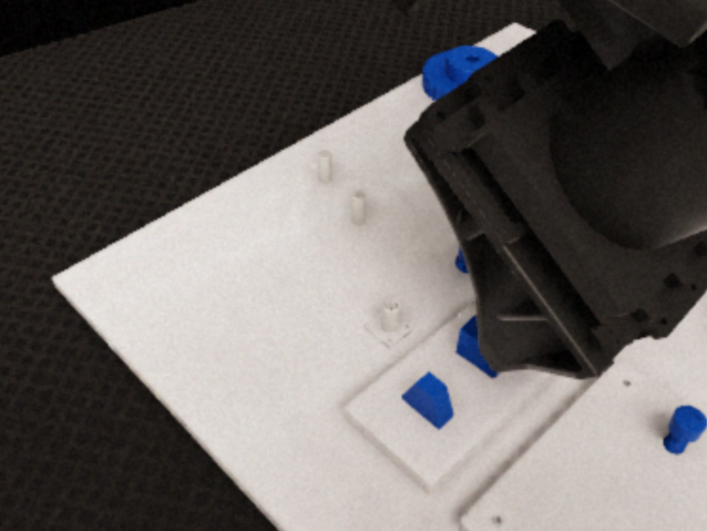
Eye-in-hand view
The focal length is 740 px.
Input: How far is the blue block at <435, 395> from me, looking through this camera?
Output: 29.7 cm.
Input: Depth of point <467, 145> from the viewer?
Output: 21.9 cm.
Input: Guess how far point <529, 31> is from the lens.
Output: 55.4 cm.
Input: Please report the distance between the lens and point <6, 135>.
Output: 46.7 cm.
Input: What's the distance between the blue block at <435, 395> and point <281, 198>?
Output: 16.8 cm.
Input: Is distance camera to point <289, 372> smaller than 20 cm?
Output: No.
